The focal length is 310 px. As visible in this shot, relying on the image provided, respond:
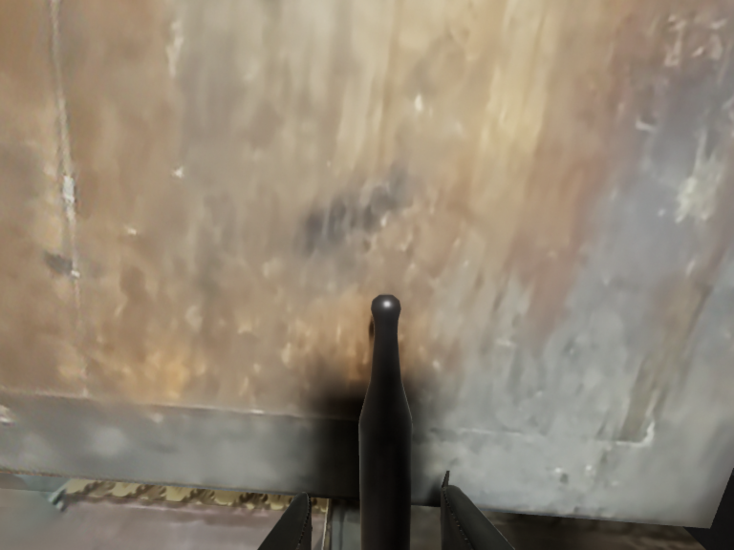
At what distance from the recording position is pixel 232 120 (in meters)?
0.067

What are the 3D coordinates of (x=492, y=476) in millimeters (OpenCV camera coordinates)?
(34, 55, 86)

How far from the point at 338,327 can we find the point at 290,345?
0.013 meters

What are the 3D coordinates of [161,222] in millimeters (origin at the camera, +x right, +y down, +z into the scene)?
(-47, -12, 71)

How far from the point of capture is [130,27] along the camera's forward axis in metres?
0.064

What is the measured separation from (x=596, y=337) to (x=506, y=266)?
30 millimetres

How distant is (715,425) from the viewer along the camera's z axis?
0.273ft

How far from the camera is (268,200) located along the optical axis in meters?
0.071

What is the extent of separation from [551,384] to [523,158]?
5.7 centimetres

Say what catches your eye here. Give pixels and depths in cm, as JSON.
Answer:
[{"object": "black dapping punch", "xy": [377, 506], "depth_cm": 7.2}]

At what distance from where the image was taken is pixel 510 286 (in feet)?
0.247

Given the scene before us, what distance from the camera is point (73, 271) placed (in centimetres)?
7.3

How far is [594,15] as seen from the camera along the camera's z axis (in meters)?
0.064

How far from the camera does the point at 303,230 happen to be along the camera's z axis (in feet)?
0.236
